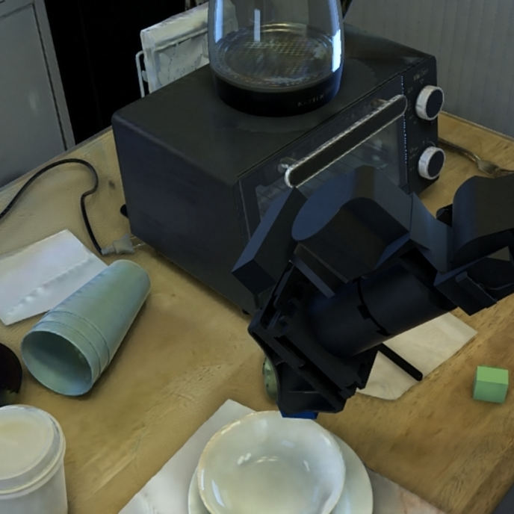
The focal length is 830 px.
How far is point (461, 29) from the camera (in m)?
2.386
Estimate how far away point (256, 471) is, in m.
0.815
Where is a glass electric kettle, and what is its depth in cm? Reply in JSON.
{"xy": [255, 3], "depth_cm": 85.9}
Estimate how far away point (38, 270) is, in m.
1.052
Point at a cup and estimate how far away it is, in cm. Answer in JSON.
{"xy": [113, 314], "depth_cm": 90.8}
